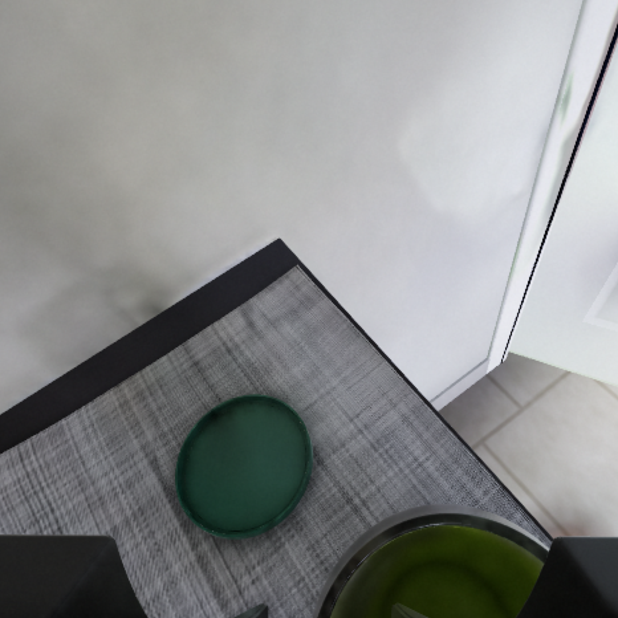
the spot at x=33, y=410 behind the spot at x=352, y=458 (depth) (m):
0.079
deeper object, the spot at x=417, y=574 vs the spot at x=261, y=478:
spot at x=261, y=478
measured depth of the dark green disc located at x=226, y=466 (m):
0.268
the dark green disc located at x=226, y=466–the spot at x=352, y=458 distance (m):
0.079
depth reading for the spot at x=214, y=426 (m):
0.285
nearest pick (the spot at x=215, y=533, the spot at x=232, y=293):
spot at x=215, y=533
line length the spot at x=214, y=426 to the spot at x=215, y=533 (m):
0.068
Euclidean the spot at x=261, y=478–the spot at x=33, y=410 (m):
0.191
